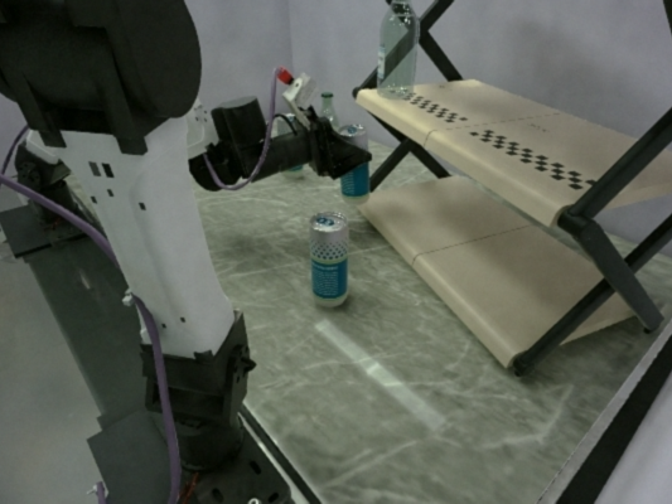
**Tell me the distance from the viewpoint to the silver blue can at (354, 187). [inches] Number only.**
29.9

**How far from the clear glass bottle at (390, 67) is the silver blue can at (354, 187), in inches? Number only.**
8.0

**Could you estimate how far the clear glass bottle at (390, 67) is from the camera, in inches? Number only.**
26.5

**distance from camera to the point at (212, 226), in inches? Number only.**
32.3

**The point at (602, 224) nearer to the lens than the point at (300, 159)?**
nope

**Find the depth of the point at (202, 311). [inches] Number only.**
13.4

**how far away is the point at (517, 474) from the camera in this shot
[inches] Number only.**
16.8

